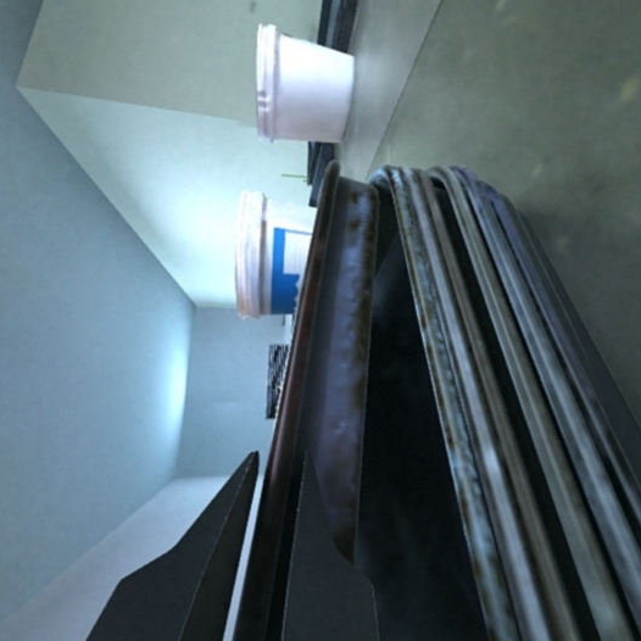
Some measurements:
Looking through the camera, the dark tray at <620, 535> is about 0.08 m away.
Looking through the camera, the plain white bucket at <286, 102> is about 0.61 m away.
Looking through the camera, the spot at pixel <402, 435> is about 0.18 m away.
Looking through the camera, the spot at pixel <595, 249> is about 0.13 m away.
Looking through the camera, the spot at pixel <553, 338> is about 0.11 m away.
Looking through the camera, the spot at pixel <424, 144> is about 0.29 m away.
